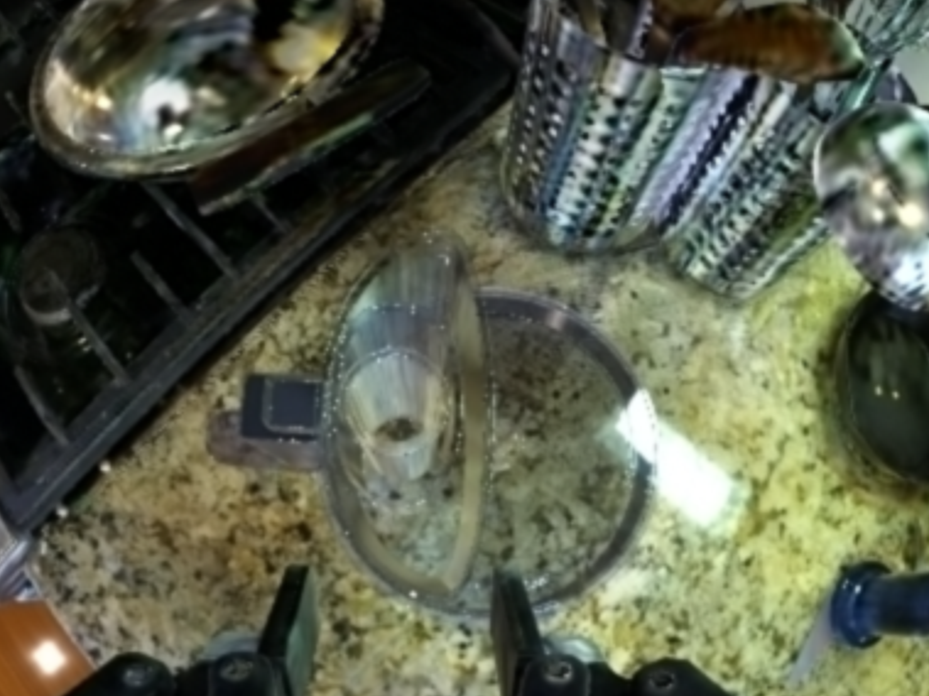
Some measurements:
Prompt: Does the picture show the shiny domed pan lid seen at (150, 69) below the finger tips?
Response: No.

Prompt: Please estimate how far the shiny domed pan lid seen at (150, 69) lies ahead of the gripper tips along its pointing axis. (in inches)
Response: Approx. 7.7 in.

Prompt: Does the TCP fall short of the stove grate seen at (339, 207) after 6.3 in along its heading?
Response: Yes.

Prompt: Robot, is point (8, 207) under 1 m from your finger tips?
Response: Yes.

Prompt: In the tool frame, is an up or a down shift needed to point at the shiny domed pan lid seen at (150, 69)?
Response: Up.

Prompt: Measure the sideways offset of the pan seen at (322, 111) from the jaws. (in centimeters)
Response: Left: 4.5 cm.

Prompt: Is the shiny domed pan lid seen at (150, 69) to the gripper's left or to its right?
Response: Left.

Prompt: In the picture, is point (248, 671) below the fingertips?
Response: Yes.

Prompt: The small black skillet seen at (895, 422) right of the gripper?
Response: Yes.

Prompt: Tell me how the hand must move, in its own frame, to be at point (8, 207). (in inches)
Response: Left: 12.8 in, then up: 4.8 in, then forward: 10.3 in.

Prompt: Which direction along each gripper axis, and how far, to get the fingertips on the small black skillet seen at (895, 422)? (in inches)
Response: Right: 14.6 in, then down: 1.7 in, then forward: 7.6 in.

